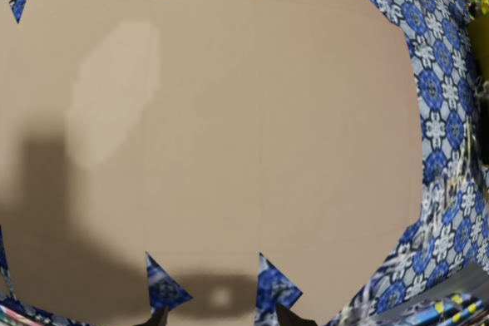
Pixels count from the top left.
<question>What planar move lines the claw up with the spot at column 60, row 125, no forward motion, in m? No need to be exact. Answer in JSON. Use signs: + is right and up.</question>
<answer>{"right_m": -0.11, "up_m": 0.11}</answer>
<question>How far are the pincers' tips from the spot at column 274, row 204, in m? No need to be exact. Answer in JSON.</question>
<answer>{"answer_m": 0.07}</answer>
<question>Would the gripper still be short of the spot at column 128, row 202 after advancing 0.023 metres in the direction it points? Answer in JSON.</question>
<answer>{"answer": false}</answer>
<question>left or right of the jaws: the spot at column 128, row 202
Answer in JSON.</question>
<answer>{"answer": "left"}</answer>
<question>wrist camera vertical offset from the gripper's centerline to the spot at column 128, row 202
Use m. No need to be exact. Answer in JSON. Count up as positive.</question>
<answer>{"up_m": 0.07}</answer>
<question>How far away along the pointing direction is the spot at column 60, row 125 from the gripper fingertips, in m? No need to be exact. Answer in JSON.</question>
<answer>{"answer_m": 0.01}</answer>
